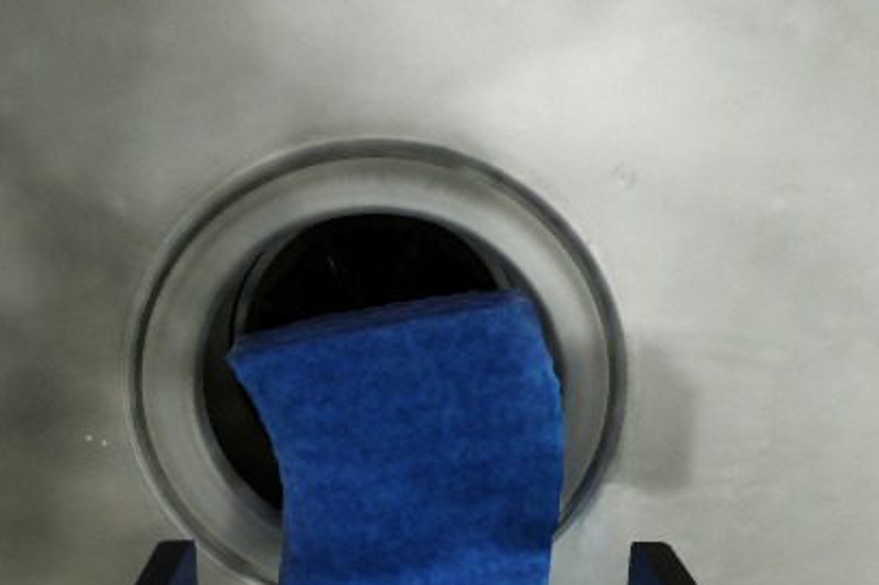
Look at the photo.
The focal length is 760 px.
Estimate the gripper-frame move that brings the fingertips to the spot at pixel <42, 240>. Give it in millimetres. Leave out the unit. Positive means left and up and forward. 83, 66, 18
